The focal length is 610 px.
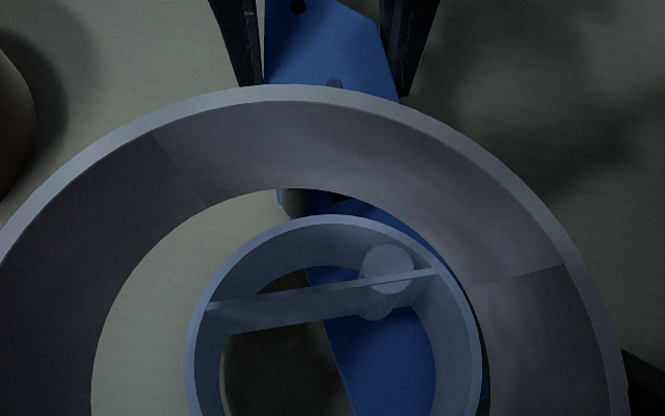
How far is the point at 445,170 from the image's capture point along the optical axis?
0.279 ft

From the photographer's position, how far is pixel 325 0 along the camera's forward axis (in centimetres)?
18.1

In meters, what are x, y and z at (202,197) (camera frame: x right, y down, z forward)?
(-0.024, -0.002, 0.113)

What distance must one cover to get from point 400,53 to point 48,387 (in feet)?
0.387

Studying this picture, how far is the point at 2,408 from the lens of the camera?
0.265ft

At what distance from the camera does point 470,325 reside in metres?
0.153

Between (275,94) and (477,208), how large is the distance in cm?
3.4

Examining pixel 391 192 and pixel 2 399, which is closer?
pixel 2 399

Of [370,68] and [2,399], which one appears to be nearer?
[2,399]

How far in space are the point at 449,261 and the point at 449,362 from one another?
0.065 meters

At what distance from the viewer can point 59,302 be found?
9.3cm

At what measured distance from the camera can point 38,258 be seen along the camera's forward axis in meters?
0.080

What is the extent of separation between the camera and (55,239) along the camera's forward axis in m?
0.081

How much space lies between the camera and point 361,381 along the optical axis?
192 millimetres

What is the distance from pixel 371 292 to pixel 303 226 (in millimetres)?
25

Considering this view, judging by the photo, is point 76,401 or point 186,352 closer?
point 76,401

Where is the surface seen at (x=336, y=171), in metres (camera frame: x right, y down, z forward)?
(0.001, -0.007, 0.108)

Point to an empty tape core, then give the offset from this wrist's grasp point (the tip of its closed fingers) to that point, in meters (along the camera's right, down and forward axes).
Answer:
[376,157], offset (0.013, -0.033, -0.003)
